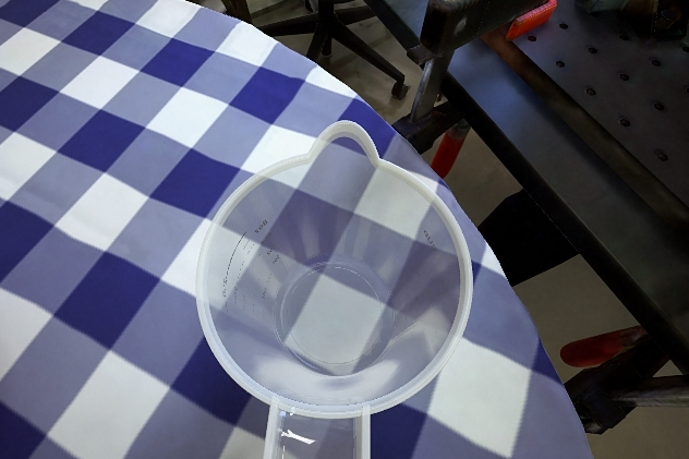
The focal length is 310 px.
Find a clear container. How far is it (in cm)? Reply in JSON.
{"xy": [367, 282], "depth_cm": 17.7}
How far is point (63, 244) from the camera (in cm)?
19.1
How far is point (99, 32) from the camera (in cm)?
26.2
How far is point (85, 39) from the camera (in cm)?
25.9
